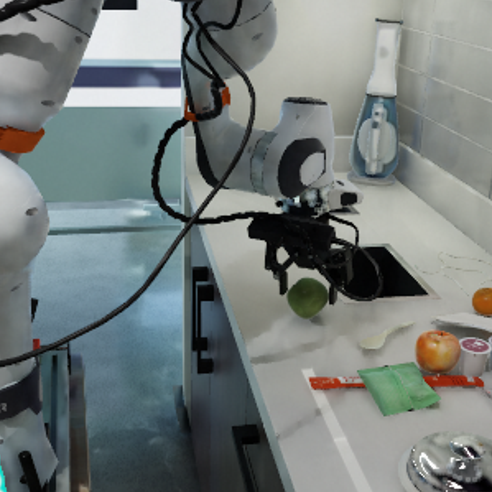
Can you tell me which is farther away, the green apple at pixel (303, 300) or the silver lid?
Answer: green apple
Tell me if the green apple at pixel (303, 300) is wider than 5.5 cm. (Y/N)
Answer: Y
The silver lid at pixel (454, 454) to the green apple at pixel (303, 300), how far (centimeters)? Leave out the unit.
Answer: 43.8
